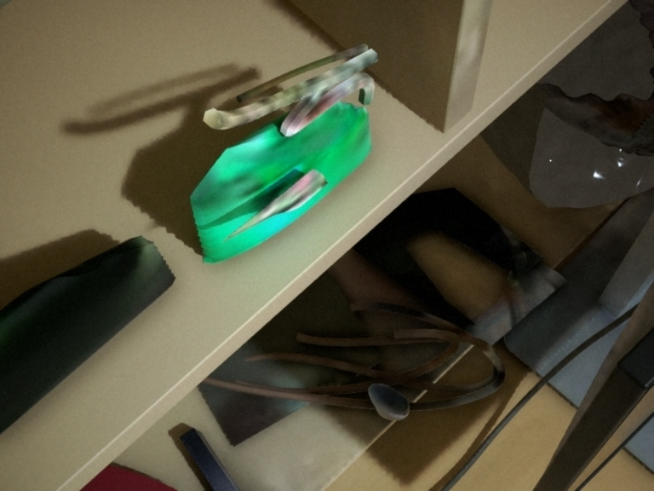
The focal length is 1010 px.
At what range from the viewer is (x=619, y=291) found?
2.883ft

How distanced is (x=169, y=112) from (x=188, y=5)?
6.0 cm

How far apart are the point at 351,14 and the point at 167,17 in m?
0.097

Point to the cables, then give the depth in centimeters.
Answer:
(382, 401), 83.2 centimeters

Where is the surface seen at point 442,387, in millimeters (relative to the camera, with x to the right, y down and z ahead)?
(100, 123, 873)

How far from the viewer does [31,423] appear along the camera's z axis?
0.409m

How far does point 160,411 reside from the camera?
1.379ft

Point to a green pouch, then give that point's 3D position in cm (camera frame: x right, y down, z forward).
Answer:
(249, 200), at (-3.0, -1.7, 39.2)

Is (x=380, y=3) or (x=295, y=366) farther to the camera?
(x=295, y=366)

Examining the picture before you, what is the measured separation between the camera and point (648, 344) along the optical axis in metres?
0.386

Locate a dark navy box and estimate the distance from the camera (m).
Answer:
[210, 459], 0.843 m

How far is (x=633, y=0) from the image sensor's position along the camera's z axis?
1.024 meters

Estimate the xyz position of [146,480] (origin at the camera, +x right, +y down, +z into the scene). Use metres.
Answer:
(-0.149, 0.194, 0.836)

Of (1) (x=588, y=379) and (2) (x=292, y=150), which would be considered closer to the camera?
(2) (x=292, y=150)

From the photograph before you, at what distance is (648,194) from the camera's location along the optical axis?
3.176ft

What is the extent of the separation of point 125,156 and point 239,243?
0.073 meters

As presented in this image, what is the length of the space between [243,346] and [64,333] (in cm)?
53.1

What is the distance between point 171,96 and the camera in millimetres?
467

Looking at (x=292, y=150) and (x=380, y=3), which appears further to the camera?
(x=380, y=3)

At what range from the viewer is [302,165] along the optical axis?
396 mm
